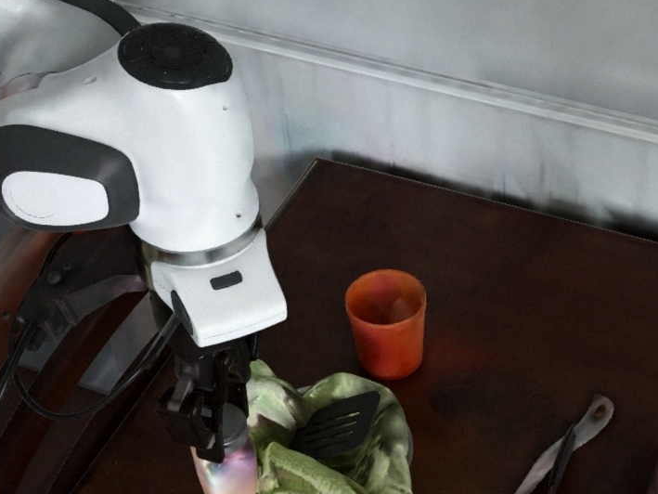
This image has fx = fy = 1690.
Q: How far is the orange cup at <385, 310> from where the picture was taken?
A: About 1.66 meters.
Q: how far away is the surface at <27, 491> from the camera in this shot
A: Maybe 2.57 meters.
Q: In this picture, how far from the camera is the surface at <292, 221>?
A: Approximately 1.82 meters.
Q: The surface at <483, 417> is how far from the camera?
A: That's 1.59 meters.
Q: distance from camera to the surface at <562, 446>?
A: I'd say 1.51 meters.
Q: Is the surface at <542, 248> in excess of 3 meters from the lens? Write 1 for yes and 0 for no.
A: 0
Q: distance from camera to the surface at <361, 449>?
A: It's roughly 1.49 meters from the lens.
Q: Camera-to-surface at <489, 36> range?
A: 1.71 meters.
